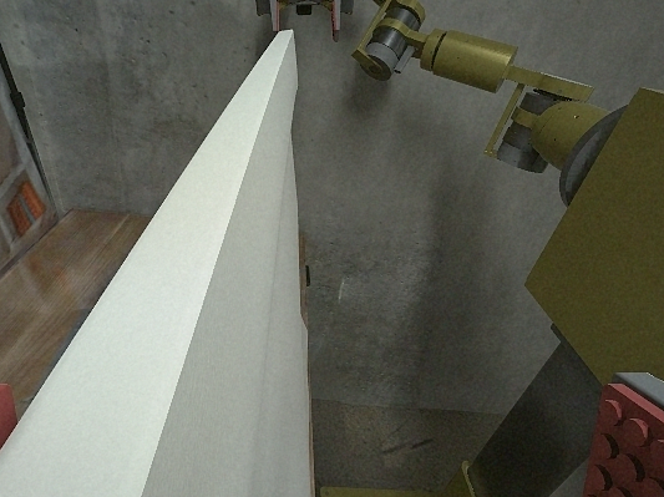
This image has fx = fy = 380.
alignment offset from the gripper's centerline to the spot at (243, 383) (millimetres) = left 16, then down 17
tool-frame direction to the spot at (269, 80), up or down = up
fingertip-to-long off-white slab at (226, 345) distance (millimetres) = 26
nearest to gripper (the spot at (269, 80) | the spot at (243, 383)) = spot at (243, 383)
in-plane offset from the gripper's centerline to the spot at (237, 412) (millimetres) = left 16, then down 19
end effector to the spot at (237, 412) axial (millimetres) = 23
